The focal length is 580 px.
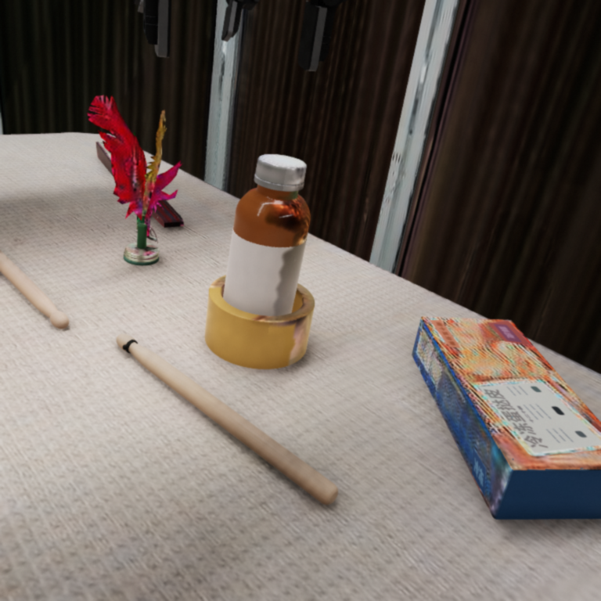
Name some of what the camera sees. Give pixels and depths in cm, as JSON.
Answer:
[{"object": "wooden drumstick", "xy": [322, 494], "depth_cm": 37.6}, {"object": "amber bottle", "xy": [272, 270], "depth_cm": 47.7}, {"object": "yellow tape roll", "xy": [290, 337], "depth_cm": 50.1}]

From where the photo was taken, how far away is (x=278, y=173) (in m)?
0.452

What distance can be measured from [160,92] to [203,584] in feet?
3.264

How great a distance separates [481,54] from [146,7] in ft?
1.743

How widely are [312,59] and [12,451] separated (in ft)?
1.041

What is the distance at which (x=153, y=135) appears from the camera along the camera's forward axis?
1.155 meters

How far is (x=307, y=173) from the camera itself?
1.007 m

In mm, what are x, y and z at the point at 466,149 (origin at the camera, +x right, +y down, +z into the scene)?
(222, -203, 780)

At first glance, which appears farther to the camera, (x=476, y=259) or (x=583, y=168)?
(x=476, y=259)

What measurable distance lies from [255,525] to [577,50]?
645 mm

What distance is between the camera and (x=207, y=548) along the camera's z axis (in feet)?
1.103

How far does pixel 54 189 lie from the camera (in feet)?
2.680

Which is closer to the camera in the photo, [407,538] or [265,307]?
[407,538]

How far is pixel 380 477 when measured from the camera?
16.14 inches

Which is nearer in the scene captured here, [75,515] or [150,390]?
[75,515]

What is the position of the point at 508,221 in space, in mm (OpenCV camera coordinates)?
(281, -106, 785)

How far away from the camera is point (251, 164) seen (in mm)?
1126

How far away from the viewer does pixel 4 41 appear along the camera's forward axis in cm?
122.2
